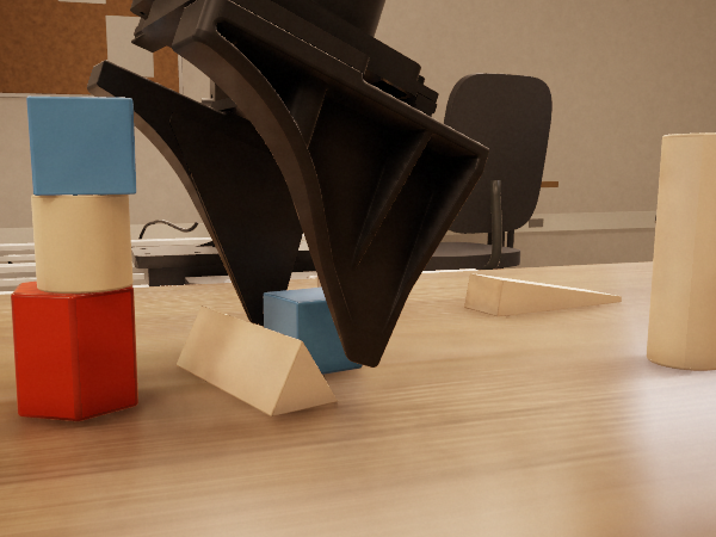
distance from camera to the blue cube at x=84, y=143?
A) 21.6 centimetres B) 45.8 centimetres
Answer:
A
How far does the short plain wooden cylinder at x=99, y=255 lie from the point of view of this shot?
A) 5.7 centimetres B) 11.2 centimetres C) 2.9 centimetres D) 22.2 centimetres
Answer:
D
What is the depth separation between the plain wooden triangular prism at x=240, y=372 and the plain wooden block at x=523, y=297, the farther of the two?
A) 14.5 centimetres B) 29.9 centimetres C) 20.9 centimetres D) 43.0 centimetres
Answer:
A
